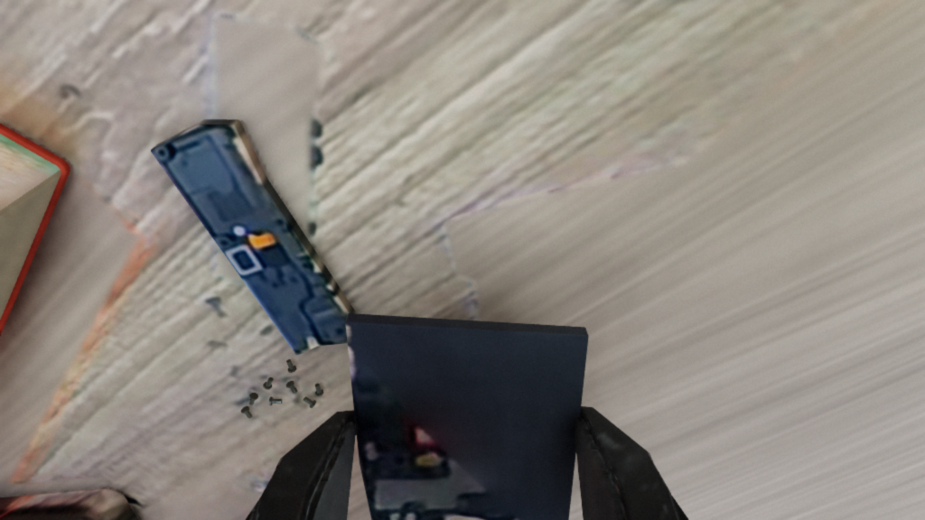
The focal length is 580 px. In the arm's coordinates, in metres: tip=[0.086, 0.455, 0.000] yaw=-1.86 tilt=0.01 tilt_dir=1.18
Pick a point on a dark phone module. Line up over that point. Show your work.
Dark phone module: at (314, 302)
Going straight down, the gripper lands at: (465, 288)
Error right in the picture ≈ -0.039 m
Error up in the picture ≈ -0.001 m
Picture right, in the arm's axes = (cos(yaw), sin(yaw)) = (cos(-1.86), sin(-1.86)) = (-0.285, -0.958)
Picture up, in the arm's axes = (-sin(yaw), cos(yaw)) = (0.958, -0.285)
Move = error right * picture right + error up * picture up = -0.039 * (-0.285, -0.958) + (-0.001) * (0.958, -0.285) = (0.010, 0.038) m
Target = tip + move = (0.086, 0.455) + (0.010, 0.038) = (0.096, 0.493) m
Length of the move = sqrt(0.010^2 + 0.038^2) = 0.039 m
Lined up before moving (within 0.02 m)? 0.039 >= 0.02, so no
